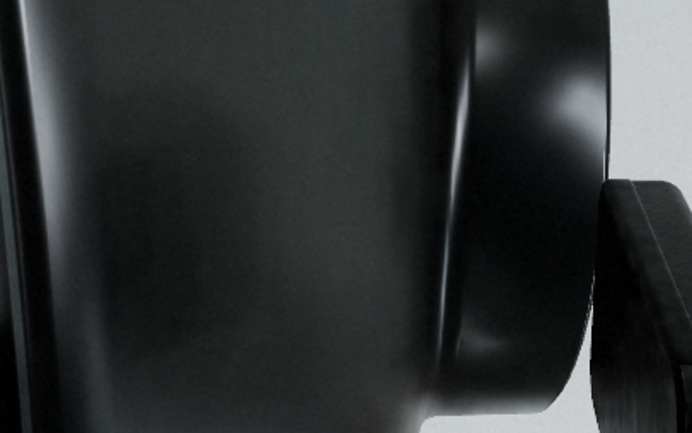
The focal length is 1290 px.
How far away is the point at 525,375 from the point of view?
0.542ft

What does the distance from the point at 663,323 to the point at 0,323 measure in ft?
0.14

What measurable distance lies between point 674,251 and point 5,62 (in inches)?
1.92

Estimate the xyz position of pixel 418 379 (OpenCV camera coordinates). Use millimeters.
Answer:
(8, 19, 147)

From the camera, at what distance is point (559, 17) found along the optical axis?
0.481ft

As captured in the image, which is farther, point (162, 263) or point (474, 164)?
point (474, 164)

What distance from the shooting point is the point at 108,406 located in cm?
8.9

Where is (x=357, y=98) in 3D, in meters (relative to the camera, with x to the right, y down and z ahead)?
(0.001, -0.011, 0.115)

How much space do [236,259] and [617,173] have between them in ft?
1.32

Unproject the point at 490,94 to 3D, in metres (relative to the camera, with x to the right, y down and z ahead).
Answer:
(0.016, -0.014, 0.146)

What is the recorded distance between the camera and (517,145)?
5.77 inches

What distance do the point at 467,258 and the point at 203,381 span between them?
5.8 cm

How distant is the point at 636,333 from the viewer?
3.61 inches

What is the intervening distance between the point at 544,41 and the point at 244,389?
0.202ft

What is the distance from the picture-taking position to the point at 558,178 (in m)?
0.15

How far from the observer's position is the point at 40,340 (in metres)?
0.08

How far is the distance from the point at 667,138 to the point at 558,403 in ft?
0.38

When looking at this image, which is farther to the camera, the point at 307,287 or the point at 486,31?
the point at 486,31

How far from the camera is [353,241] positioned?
11.8 centimetres

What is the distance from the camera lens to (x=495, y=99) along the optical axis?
0.15m

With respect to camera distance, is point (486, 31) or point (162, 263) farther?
point (486, 31)
